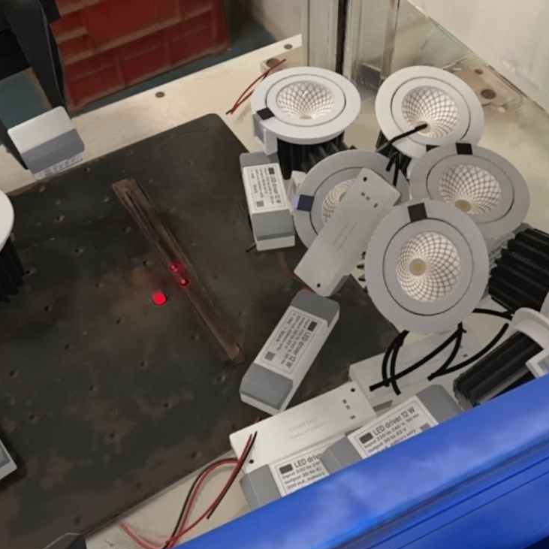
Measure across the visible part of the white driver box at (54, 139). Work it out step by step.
Physical size: about 3.0 cm
Edges: (21, 156), (76, 130)
Size in pixels = sqrt((76 - 21)^2 + (156 - 130)^2) = 61 px
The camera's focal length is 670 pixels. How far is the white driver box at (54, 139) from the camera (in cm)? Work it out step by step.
Distance = focal length * physical size / size in pixels = 670 * 3.0 / 61 = 33.0 cm
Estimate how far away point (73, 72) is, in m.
1.730
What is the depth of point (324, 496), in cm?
20.8
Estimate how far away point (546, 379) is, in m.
0.231
